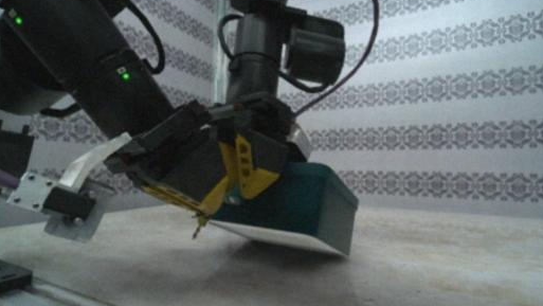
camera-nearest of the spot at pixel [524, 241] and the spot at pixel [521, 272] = spot at pixel [521, 272]
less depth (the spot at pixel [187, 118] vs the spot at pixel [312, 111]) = spot at pixel [187, 118]
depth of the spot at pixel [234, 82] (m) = 0.31
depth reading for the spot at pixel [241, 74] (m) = 0.31
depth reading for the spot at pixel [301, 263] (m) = 0.34
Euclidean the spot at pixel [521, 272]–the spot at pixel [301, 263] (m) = 0.24
